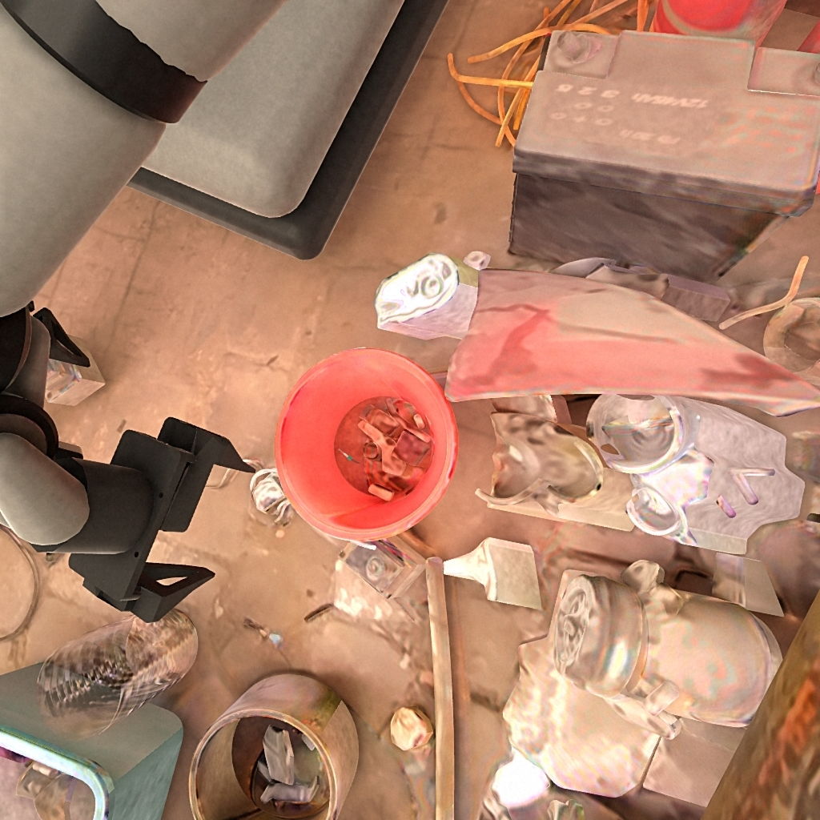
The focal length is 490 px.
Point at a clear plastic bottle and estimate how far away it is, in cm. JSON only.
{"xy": [129, 654], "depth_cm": 49.2}
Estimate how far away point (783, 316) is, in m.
0.49
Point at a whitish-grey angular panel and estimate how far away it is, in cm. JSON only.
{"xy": [693, 480], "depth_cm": 44.1}
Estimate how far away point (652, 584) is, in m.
0.47
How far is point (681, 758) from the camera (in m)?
0.50
